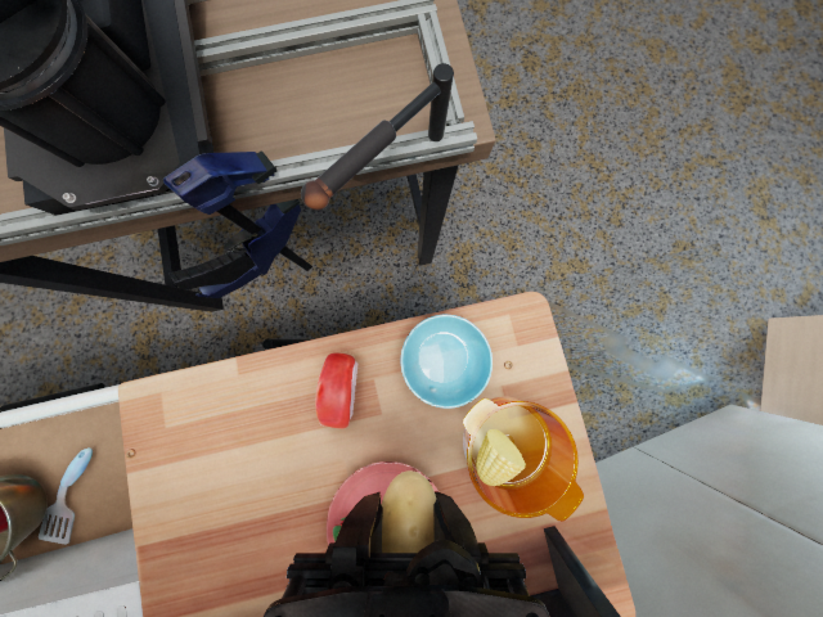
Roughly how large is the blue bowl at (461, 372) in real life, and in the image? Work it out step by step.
Physical size ≈ 7.4 cm
Edge pixels: (446, 315), (446, 408)
Size in the image = 408 - 315 = 93 px
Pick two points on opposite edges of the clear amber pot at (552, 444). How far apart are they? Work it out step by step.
Physical size ≈ 8.1 cm
Edge pixels: (468, 467), (577, 451)
Size in the image = √((577 - 468)² + (467 - 451)²) = 110 px
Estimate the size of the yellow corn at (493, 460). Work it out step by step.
Physical size ≈ 3.7 cm
Edge pixels: (477, 474), (512, 444)
Size in the image = √((512 - 477)² + (474 - 444)²) = 46 px
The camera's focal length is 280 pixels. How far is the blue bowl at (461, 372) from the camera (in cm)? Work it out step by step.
Distance from the camera = focal length × physical size / size in the image = 280 × 7.4 / 93 = 22.3 cm
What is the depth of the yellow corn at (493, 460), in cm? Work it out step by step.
Distance from the camera = focal length × physical size / size in the image = 280 × 3.7 / 46 = 22.5 cm
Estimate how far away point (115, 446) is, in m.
0.323
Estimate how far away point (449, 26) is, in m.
0.281
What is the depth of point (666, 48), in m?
0.880
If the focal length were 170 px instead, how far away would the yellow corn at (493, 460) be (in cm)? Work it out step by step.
Distance from the camera = focal length × physical size / size in the image = 170 × 3.7 / 46 = 13.7 cm
